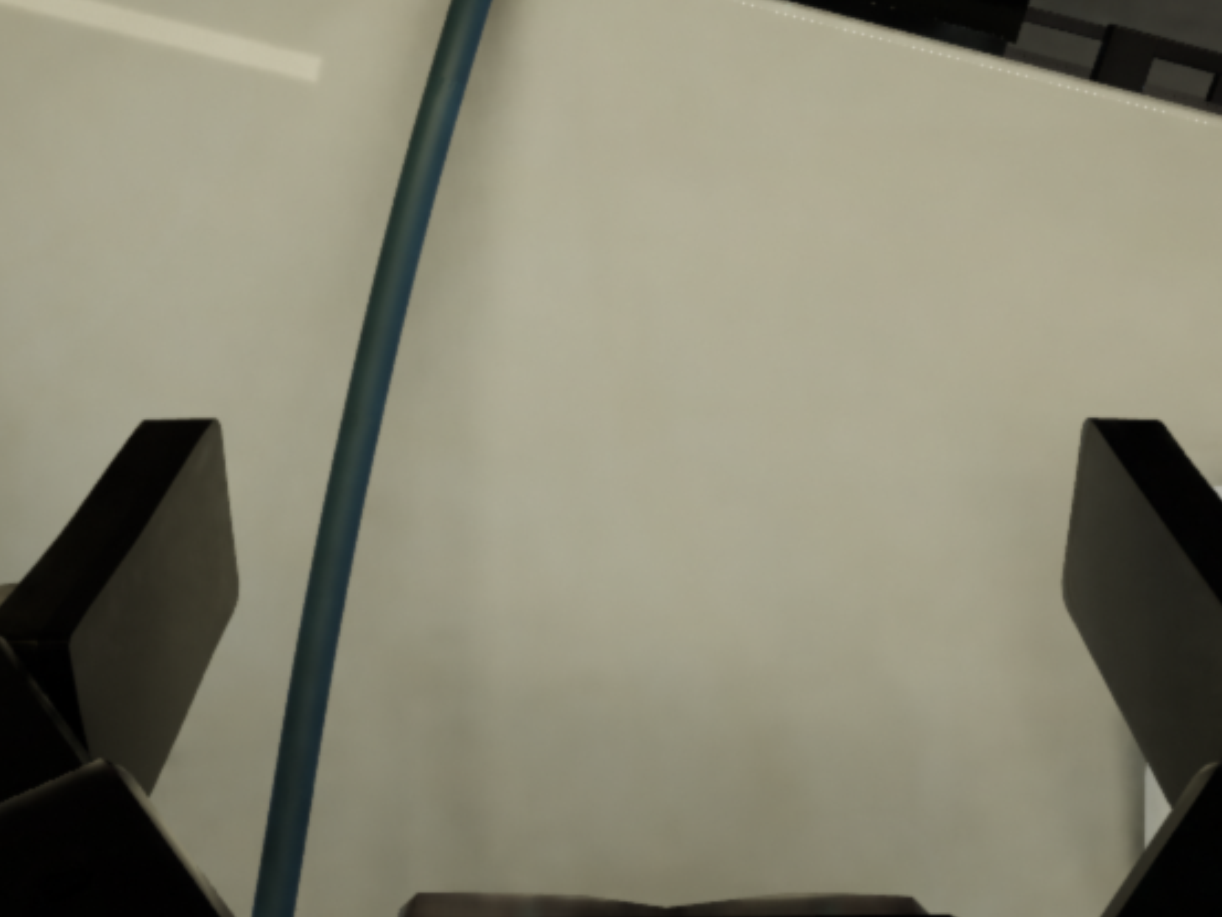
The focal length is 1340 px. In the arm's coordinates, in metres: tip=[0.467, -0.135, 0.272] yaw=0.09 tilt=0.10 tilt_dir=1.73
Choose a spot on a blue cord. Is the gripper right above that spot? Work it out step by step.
Blue cord: at (407, 226)
Spot straight below the gripper: (637, 167)
Offset right in the picture ~ -0.050 m
Offset up in the picture ~ -0.006 m
Picture right, in the arm's axes = (cos(yaw), sin(yaw)) = (cos(0.09), sin(0.09)) = (0.996, 0.090)
Picture up, in the arm's axes = (-sin(yaw), cos(yaw)) = (-0.090, 0.996)
Move = offset right * picture right + offset up * picture up = -0.050 * (0.996, 0.090) + (-0.006) * (-0.090, 0.996) = (-0.049, -0.010) m
New position = tip + move = (0.467, -0.135) + (-0.049, -0.010) = (0.418, -0.145) m
Distance to move = sqrt((-0.049)**2 + (-0.010)**2) = 0.050 m
Lined up (within 0.02 m)? 0.050 >= 0.02, so no
